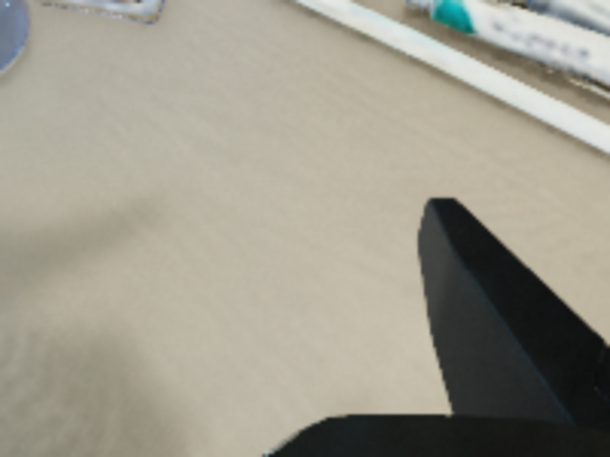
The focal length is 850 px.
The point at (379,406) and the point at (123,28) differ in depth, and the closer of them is the point at (379,406).
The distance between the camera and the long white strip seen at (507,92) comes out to 38 centimeters.
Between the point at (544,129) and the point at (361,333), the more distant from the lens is the point at (544,129).
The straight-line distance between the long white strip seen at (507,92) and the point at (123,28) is 17 centimeters.
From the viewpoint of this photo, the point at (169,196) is 34 centimeters away.
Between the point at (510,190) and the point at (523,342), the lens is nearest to the point at (523,342).
